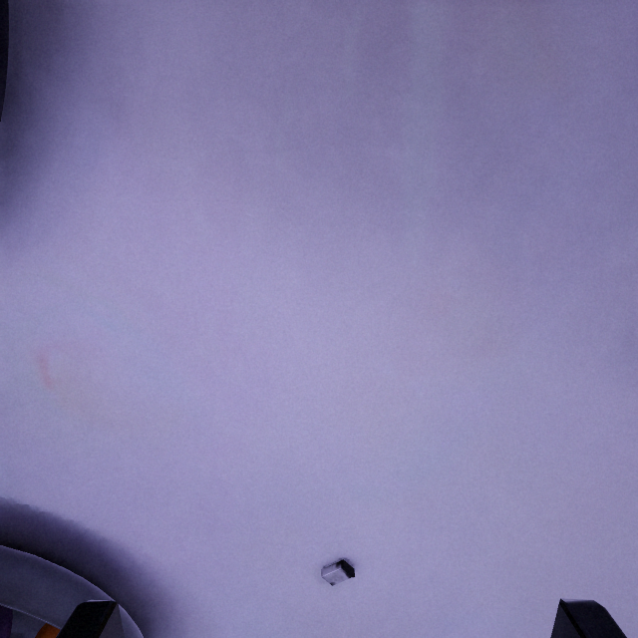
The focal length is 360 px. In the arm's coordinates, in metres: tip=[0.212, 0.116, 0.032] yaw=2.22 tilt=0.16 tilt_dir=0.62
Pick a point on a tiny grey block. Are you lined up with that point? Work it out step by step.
Tiny grey block: pixel (335, 569)
Spot straight below the gripper: (327, 357)
Offset right in the picture ≈ 0.006 m
Offset up in the picture ≈ -0.151 m
Picture right, in the arm's axes = (cos(yaw), sin(yaw)) = (cos(2.22), sin(2.22)) = (-0.605, 0.797)
Picture up, in the arm's axes = (-sin(yaw), cos(yaw)) = (-0.797, -0.605)
Move = offset right × picture right + offset up × picture up = 0.006 × (-0.605, 0.797) + (-0.151) × (-0.797, -0.605) = (0.117, 0.096) m
Goal = tip + move = (0.212, 0.116) + (0.117, 0.096) = (0.329, 0.212) m
Distance to move = √(0.117² + 0.096²) = 0.151 m
Lined up (within 0.02 m)? 0.151 ≥ 0.02, so no
